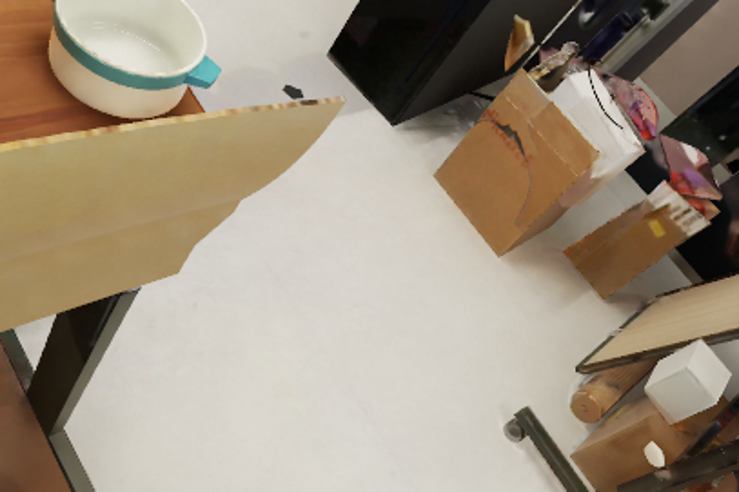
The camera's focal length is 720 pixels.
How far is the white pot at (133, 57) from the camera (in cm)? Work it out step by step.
True size ≈ 13.0 cm
Opposite edges: (49, 48), (203, 26)
Size in pixels = √((203 - 49)² + (48 - 26)²) = 156 px
Depth = focal length × true size / size in pixels = 720 × 13.0 / 156 = 60.0 cm
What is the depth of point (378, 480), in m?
1.408
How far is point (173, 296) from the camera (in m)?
1.427
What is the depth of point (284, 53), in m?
2.027
